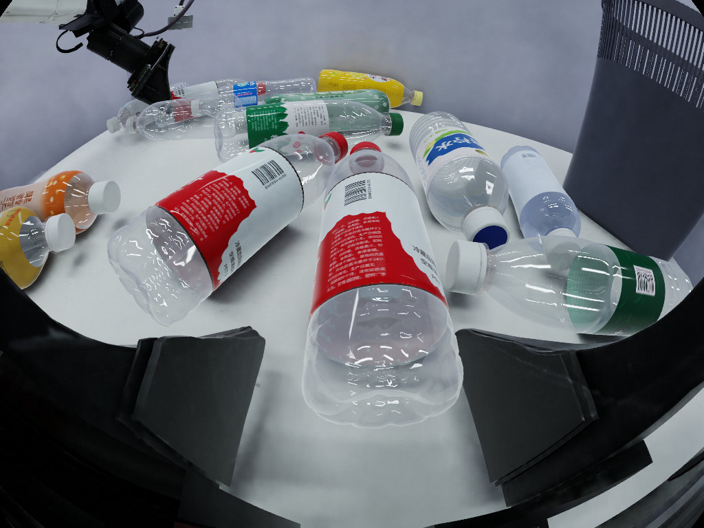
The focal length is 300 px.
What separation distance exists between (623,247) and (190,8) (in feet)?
2.942

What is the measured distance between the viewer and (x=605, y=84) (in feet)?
0.673

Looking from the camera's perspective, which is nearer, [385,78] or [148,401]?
[148,401]

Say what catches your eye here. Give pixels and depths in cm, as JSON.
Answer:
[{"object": "grey bin", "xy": [642, 127], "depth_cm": 18.4}, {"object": "clear plastic bottle", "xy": [181, 117], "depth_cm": 32.9}, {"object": "pale blue plastic bottle", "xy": [535, 199], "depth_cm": 21.0}]

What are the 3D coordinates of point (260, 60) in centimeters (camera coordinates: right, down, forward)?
(-19.7, -43.5, 51.0)

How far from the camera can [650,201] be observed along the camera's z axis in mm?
211

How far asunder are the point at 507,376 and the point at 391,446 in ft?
0.230

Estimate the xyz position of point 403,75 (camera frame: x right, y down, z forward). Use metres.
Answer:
(0.105, -0.383, 0.512)

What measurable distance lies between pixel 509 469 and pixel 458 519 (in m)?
0.054

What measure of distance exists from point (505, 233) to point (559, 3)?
24.41 inches

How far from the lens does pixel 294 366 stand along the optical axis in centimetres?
14.7

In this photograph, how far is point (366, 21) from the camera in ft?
1.445

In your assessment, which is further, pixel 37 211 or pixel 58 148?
pixel 58 148

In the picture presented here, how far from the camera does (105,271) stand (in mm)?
180

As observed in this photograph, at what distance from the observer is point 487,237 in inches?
6.99

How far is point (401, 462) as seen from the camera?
113 mm

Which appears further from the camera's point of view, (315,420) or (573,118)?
(573,118)

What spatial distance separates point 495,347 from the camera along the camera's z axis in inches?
3.49
